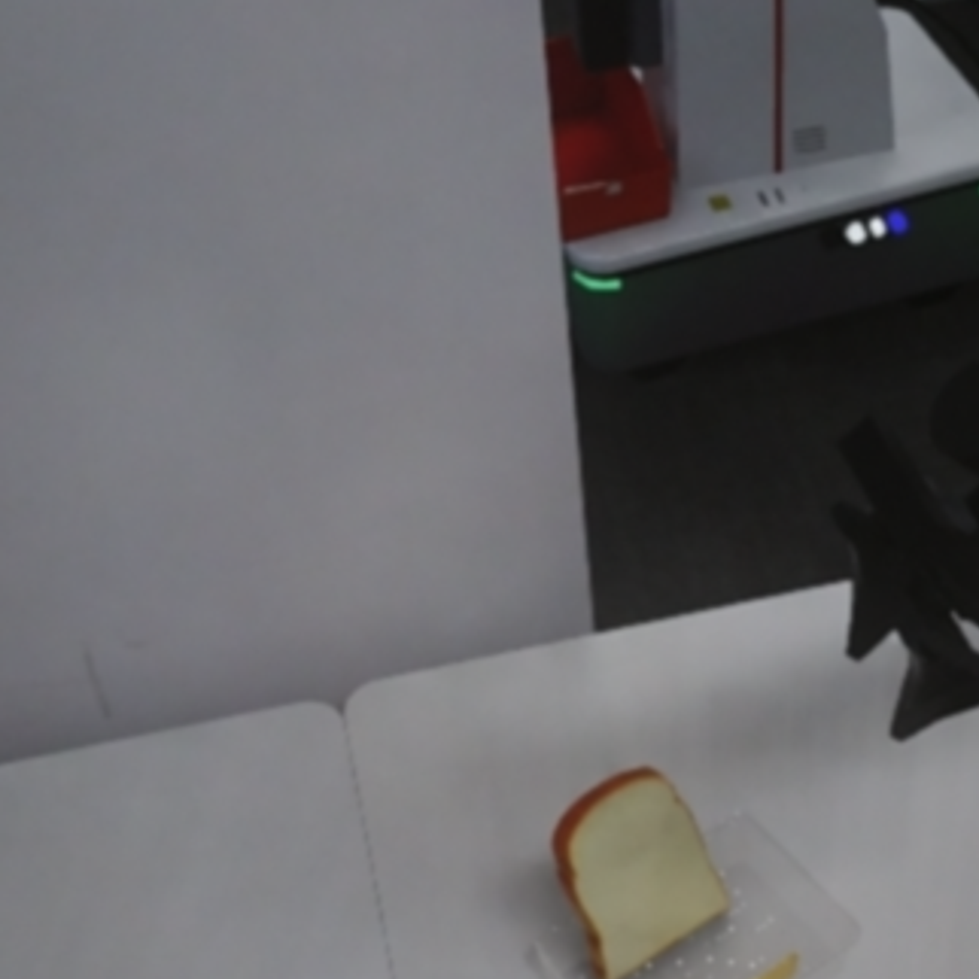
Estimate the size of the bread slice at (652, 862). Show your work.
Real size ≈ 10.6 cm
Edge pixels: (568, 898), (701, 842)
Apparent size = √((701 - 568)² + (898 - 842)²) = 144 px
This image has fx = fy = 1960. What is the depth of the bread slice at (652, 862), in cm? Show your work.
Depth = focal length × real size / apparent size = 1960 × 10.6 / 144 = 144.3 cm
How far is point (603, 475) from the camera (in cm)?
281.1
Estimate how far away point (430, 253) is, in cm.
130.2
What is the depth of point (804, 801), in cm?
148.0
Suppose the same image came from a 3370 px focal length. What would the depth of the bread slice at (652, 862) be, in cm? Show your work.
Depth = focal length × real size / apparent size = 3370 × 10.6 / 144 = 248.1 cm
